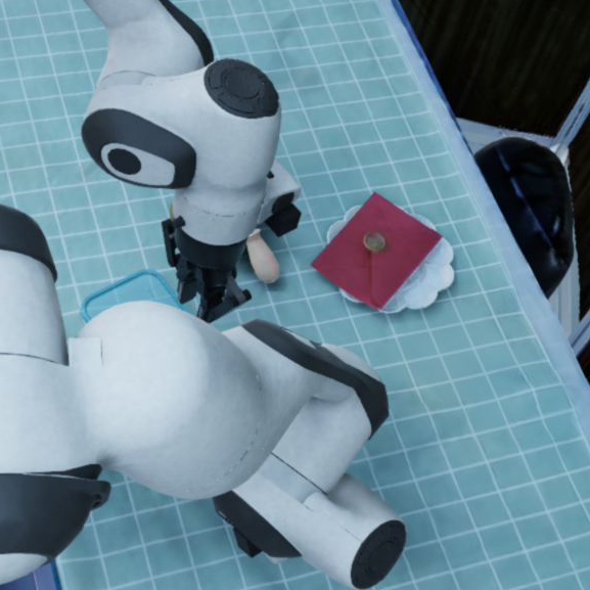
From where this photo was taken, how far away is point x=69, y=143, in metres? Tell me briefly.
Close to 1.52 meters.
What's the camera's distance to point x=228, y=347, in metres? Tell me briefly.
0.68 meters or so.
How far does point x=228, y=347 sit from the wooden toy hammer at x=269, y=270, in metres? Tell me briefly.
Estimated: 0.75 meters.
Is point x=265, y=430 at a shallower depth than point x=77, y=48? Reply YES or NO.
YES.
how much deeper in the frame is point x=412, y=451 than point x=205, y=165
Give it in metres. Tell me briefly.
0.34 meters, approximately.
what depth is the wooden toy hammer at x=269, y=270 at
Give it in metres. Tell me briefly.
1.43 meters from the camera.
